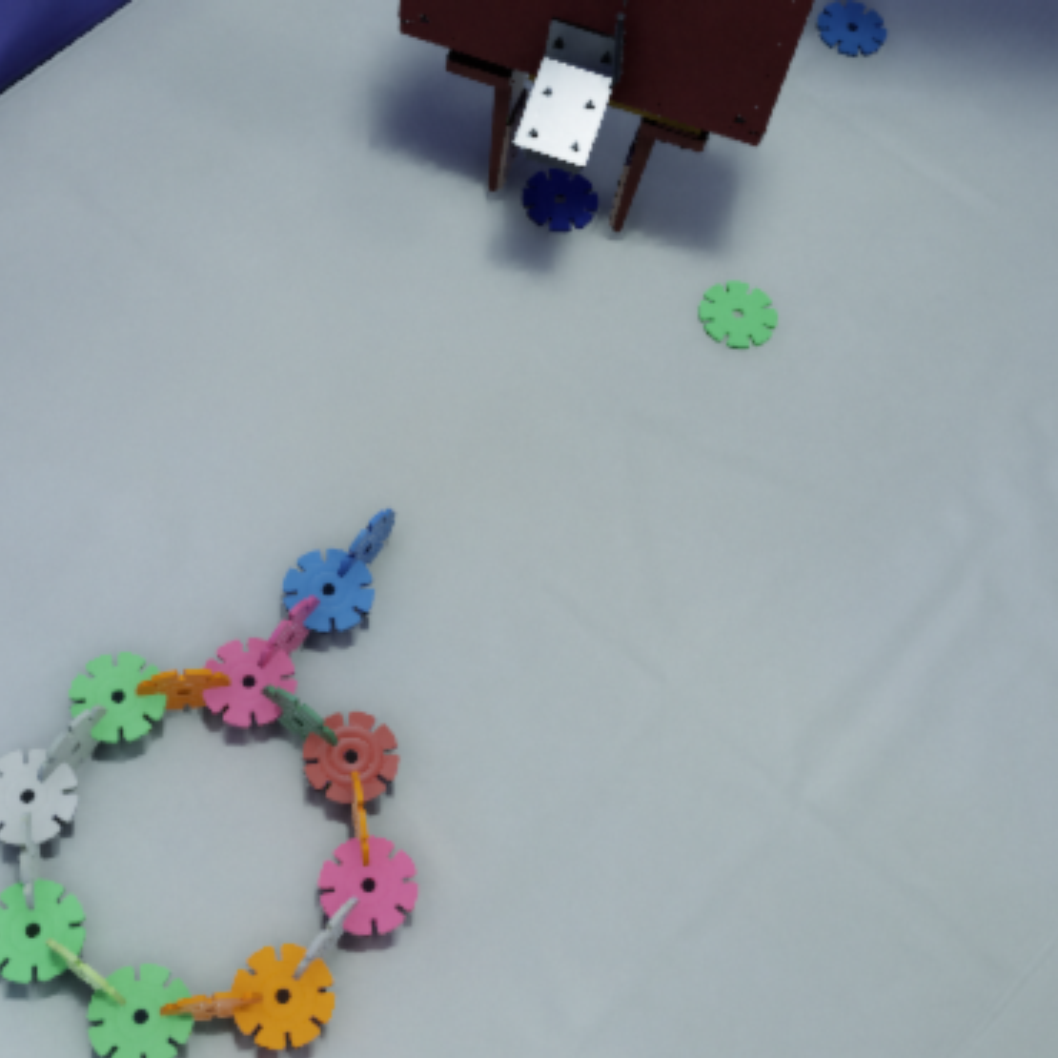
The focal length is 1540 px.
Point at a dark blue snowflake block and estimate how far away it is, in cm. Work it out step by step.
Position in the image: (553, 184)
Edge pixels: (520, 200), (597, 200)
Apparent span = 597 − 520 = 77 px
Actual span ≈ 3.3 cm
Distance = focal length × actual span / apparent span = 1540 × 3.3 / 77 = 66.0 cm
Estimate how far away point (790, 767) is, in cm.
55.5
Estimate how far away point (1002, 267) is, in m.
0.662
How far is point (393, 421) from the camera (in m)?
0.604
